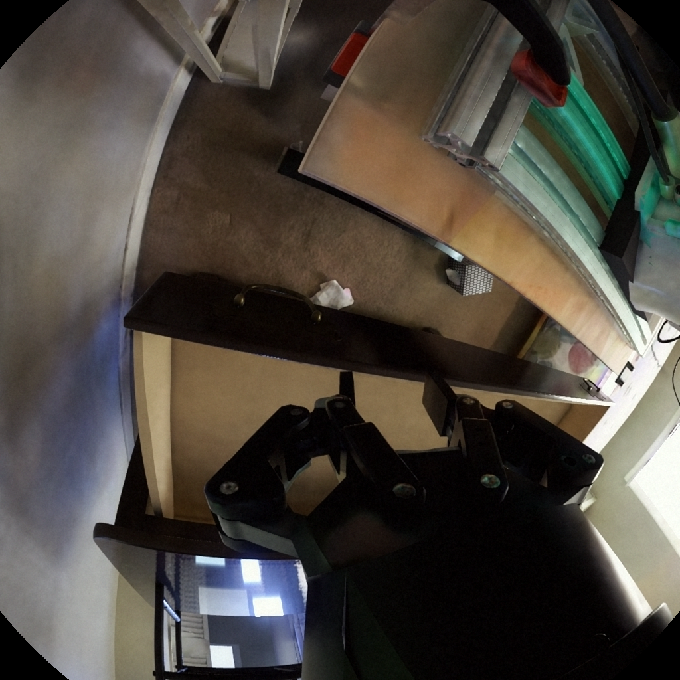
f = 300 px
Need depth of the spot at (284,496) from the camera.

Approximately 7.6 centimetres

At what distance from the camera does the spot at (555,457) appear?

Approximately 8.1 centimetres

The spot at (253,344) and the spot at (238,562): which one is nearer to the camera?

The spot at (253,344)

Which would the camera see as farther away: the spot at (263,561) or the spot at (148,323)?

The spot at (263,561)

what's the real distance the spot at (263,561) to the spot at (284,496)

Approximately 26.5 centimetres

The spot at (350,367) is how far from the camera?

Approximately 20.6 centimetres

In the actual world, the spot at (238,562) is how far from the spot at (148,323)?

Approximately 26.0 centimetres

